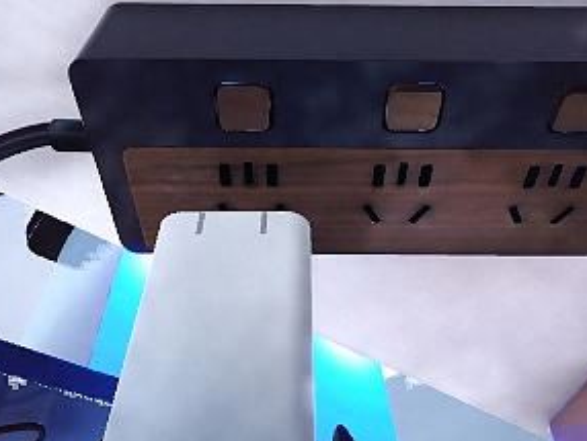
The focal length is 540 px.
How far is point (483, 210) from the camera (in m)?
0.155
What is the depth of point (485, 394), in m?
0.291
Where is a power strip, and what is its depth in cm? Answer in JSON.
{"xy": [278, 103], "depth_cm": 13.1}
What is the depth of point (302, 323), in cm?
9.2
